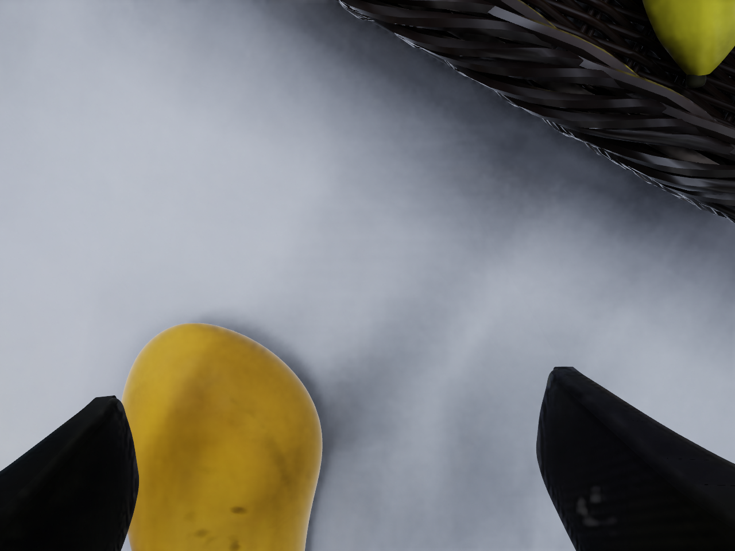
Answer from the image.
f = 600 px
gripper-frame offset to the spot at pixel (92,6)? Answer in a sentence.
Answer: Measured from the fingertips in gripper coordinates, the spot at pixel (92,6) lies 7.5 cm left, 8.1 cm up and 11.4 cm forward.
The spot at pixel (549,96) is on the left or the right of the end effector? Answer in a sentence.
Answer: That's right.
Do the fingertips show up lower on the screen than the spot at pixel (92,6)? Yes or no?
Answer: Yes.
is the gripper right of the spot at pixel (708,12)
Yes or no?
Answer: No
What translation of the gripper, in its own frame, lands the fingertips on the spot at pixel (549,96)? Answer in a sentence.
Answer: It's 4.1 cm right, 6.1 cm up and 1.4 cm forward.
